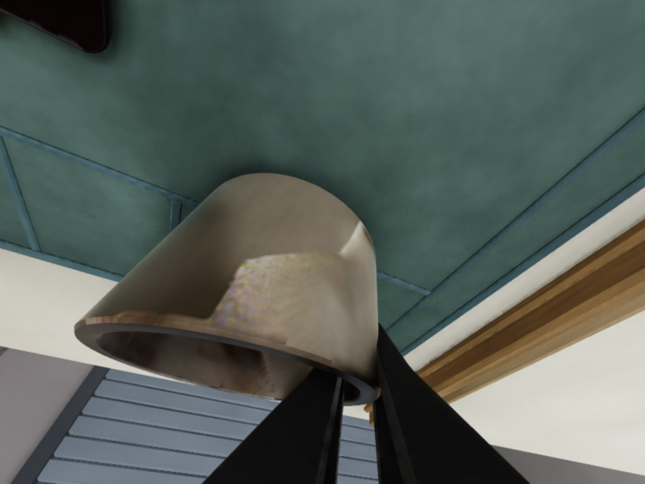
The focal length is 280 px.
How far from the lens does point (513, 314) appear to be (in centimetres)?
16.0

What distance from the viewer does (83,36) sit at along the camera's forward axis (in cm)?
8.4

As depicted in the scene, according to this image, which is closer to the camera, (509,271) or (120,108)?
(120,108)

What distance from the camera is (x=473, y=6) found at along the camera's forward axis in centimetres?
7.5

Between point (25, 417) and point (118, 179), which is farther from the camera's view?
point (25, 417)

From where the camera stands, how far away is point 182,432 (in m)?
1.37

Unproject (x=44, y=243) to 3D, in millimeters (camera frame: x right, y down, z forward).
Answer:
(-148, 1, 161)

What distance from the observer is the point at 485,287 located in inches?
5.90

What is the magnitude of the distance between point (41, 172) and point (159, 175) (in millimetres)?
52

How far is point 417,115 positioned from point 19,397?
6.306 feet

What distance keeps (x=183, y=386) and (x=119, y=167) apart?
169.5cm

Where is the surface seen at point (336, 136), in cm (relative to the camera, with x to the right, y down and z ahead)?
(0.6, -3.9, 10.3)

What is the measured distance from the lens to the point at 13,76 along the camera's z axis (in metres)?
0.10

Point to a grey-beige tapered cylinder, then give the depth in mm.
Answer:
[302,261], 78 mm

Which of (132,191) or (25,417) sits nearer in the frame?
(132,191)

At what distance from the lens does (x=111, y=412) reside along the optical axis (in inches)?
52.56

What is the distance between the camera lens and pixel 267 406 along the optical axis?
155.8 cm

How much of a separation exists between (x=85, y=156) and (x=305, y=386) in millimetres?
127
